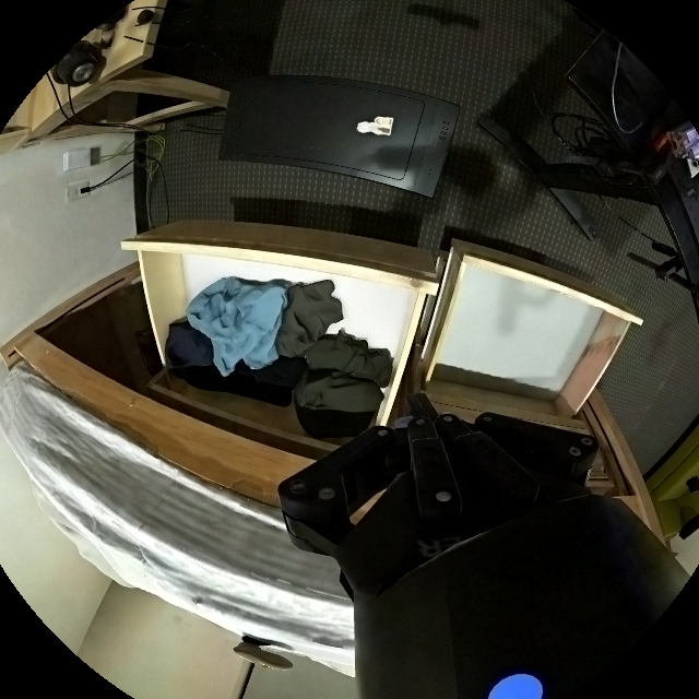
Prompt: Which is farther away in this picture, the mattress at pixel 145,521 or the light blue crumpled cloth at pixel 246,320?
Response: I'd go with the light blue crumpled cloth.

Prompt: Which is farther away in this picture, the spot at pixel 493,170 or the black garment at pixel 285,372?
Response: I'd go with the spot at pixel 493,170.

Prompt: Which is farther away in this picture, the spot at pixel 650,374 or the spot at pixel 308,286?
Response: I'd go with the spot at pixel 650,374.

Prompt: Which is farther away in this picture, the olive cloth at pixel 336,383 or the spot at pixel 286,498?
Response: I'd go with the olive cloth at pixel 336,383.

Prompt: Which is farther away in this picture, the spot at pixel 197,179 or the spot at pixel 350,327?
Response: I'd go with the spot at pixel 197,179.

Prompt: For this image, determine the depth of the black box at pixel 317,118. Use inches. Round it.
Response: I'd say 19 inches.

